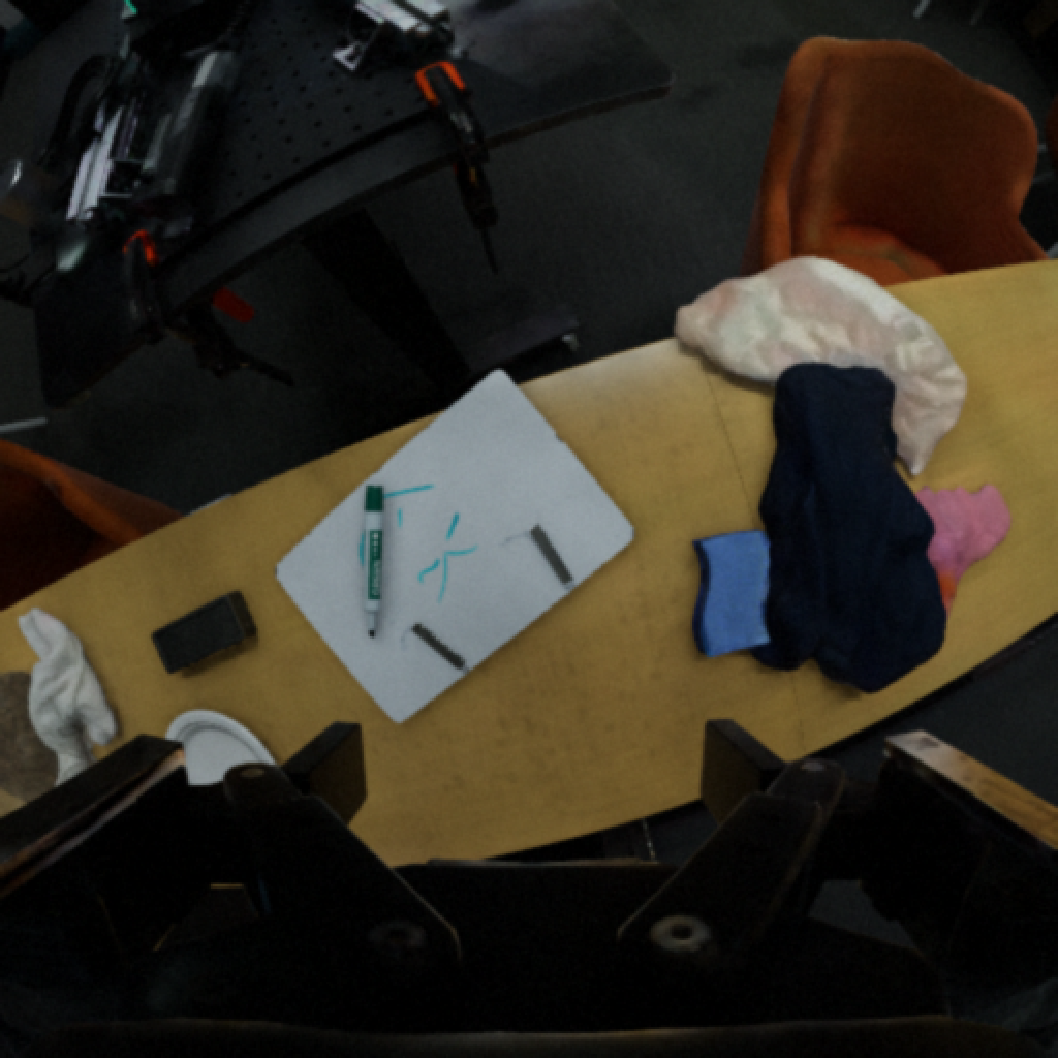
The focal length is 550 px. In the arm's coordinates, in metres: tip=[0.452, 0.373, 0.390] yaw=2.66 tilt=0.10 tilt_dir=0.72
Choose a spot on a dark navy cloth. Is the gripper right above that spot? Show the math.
Dark navy cloth: pixel (829, 600)
Going straight down, the gripper lands at: (544, 573)
Gap right in the image: about 0.257 m
Gap up in the image: about -0.021 m
Image right, in the arm's axes = (cos(yaw), sin(yaw)) = (cos(2.66), sin(2.66)) = (-0.886, 0.463)
Image up, in the arm's axes = (-sin(yaw), cos(yaw)) = (-0.463, -0.886)
Move = gap right * image right + gap up * image up = 0.257 * (-0.886, 0.463) + (-0.021) * (-0.463, -0.886) = (-0.218, 0.138) m
Target = tip + move = (0.452, 0.373) + (-0.218, 0.138) = (0.234, 0.511) m
Distance to move = sqrt((-0.218)^2 + 0.138^2) = 0.258 m
Lined up (within 0.02 m)? 0.258 >= 0.02, so no
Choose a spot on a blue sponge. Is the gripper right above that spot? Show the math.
Blue sponge: pixel (738, 627)
Going straight down, the gripper lands at: (544, 573)
Gap right in the image: about 0.181 m
Gap up in the image: about -0.050 m
Image right, in the arm's axes = (cos(yaw), sin(yaw)) = (cos(2.66), sin(2.66)) = (-0.886, 0.463)
Image up, in the arm's axes = (-sin(yaw), cos(yaw)) = (-0.463, -0.886)
Move = gap right * image right + gap up * image up = 0.181 * (-0.886, 0.463) + (-0.050) * (-0.463, -0.886) = (-0.137, 0.128) m
Target = tip + move = (0.452, 0.373) + (-0.137, 0.128) = (0.315, 0.501) m
Distance to move = sqrt((-0.137)^2 + 0.128^2) = 0.187 m
Lined up (within 0.02 m)? 0.187 >= 0.02, so no
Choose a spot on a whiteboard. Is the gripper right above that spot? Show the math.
Whiteboard: pixel (501, 501)
Going straight down, the gripper lands at: (544, 573)
Gap right in the image: about -0.039 m
Gap up in the image: about 0.066 m
Image right, in the arm's axes = (cos(yaw), sin(yaw)) = (cos(2.66), sin(2.66)) = (-0.886, 0.463)
Image up, in the arm's axes = (-sin(yaw), cos(yaw)) = (-0.463, -0.886)
Move = gap right * image right + gap up * image up = -0.039 * (-0.886, 0.463) + 0.066 * (-0.463, -0.886) = (0.004, -0.077) m
Target = tip + move = (0.452, 0.373) + (0.004, -0.077) = (0.456, 0.296) m
Distance to move = sqrt(0.004^2 + (-0.077)^2) = 0.077 m
Lined up (within 0.02 m)? 0.077 >= 0.02, so no
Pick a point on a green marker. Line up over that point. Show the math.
Green marker: pixel (372, 532)
Going straight down, the gripper lands at: (544, 573)
Gap right in the image: about -0.155 m
Gap up in the image: about 0.039 m
Image right, in the arm's axes = (cos(yaw), sin(yaw)) = (cos(2.66), sin(2.66)) = (-0.886, 0.463)
Image up, in the arm's axes = (-sin(yaw), cos(yaw)) = (-0.463, -0.886)
Move = gap right * image right + gap up * image up = -0.155 * (-0.886, 0.463) + 0.039 * (-0.463, -0.886) = (0.119, -0.106) m
Target = tip + move = (0.452, 0.373) + (0.119, -0.106) = (0.571, 0.267) m
Distance to move = sqrt(0.119^2 + (-0.106)^2) = 0.159 m
Lined up before the move (within 0.02 m)? 0.159 >= 0.02, so no
